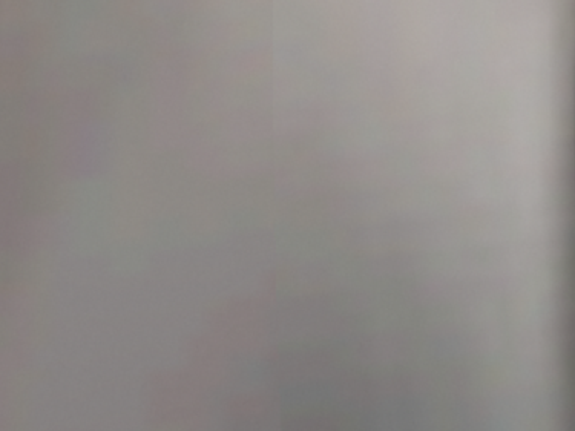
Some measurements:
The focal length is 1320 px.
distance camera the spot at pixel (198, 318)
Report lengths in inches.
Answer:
3.1 in
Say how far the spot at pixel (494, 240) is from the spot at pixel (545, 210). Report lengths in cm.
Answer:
0.4 cm
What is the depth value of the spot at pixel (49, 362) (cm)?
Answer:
7.9 cm
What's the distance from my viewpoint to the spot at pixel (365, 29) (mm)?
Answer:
82 mm
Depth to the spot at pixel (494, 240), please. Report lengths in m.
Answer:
0.082 m
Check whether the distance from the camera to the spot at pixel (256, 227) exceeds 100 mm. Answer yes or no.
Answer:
no
